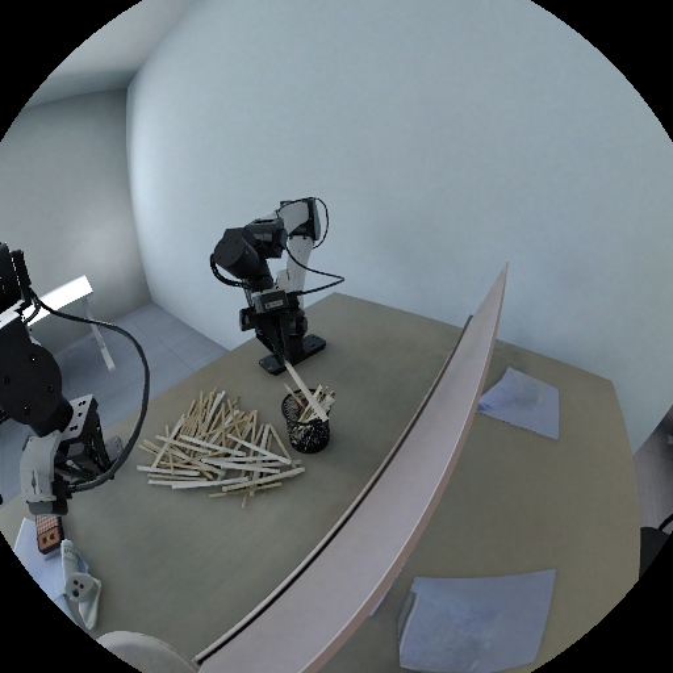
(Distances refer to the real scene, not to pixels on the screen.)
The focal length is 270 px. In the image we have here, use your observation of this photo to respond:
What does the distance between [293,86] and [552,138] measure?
99.9 centimetres

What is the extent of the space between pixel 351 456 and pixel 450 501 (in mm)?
204

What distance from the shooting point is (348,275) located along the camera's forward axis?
1083 mm

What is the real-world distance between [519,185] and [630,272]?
17.56 inches

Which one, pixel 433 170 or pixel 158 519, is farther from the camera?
pixel 433 170

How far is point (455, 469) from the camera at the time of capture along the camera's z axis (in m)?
0.43

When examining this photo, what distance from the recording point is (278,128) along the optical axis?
36.22 inches

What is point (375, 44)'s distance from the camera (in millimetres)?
527

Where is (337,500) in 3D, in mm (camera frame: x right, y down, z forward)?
(1, 277, 395)

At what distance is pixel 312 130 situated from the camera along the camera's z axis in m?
0.85

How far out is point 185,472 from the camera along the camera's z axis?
412mm

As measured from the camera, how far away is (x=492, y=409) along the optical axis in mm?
551

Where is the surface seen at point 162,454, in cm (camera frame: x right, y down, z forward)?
(-36.2, 24.5, 43.7)

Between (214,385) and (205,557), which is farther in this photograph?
(214,385)

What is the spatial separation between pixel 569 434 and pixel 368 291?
0.87 metres

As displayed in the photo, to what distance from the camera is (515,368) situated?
0.68 m

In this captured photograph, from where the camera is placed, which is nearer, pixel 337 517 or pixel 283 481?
pixel 337 517
